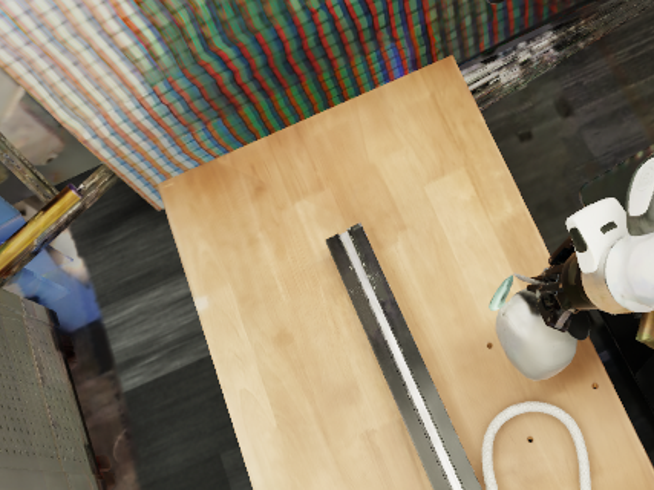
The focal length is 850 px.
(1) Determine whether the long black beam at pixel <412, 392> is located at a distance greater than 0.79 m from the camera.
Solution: yes
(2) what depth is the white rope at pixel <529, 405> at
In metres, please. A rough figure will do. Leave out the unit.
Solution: 1.3
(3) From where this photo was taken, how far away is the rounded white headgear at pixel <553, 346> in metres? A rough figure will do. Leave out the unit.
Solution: 1.1
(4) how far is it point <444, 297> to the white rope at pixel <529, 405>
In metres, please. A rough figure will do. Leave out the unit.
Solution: 0.2
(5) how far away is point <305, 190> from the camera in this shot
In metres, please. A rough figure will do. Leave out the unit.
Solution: 1.5
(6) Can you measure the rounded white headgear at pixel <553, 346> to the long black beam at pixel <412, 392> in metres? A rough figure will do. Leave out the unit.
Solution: 0.3
